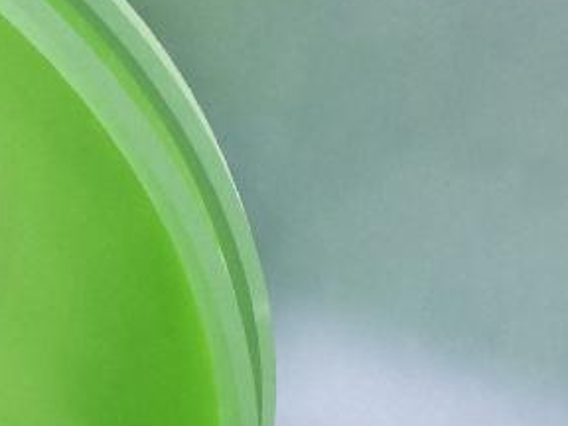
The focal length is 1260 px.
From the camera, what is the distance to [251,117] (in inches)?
6.77

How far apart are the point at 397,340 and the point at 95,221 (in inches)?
2.13

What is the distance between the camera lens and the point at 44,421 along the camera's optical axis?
0.534ft

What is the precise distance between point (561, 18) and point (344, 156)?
0.034 metres

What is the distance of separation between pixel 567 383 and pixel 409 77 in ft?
0.165

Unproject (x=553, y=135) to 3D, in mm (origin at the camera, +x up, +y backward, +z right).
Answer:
(10, -168, 35)

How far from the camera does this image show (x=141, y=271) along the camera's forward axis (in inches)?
5.76

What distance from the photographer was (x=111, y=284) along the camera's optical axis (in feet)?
0.499

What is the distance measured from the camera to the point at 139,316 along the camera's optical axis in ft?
0.490

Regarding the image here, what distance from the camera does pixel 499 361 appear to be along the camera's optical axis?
183mm

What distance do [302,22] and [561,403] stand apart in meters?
0.066

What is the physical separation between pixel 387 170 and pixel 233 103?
0.89 inches

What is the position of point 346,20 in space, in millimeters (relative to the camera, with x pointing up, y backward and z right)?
(25, -164, 8)

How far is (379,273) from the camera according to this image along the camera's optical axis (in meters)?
0.180

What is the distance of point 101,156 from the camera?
0.467ft

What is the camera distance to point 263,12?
0.542 ft

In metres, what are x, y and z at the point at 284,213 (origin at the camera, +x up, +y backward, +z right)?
(0.000, -0.178, 0.000)
